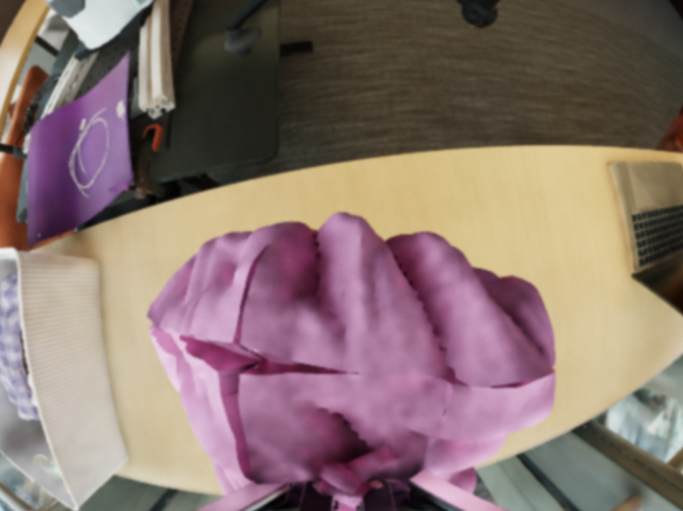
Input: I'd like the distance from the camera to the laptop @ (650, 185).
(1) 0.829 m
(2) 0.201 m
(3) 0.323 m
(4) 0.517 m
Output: (3) 0.323 m
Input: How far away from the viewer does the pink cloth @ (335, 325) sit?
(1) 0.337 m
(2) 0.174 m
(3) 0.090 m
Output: (3) 0.090 m
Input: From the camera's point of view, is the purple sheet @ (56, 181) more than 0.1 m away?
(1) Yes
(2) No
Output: (1) Yes
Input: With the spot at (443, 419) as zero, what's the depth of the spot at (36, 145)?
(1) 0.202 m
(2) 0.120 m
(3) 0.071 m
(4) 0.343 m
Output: (1) 0.202 m
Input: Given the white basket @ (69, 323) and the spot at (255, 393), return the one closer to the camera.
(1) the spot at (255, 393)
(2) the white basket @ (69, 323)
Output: (1) the spot at (255, 393)
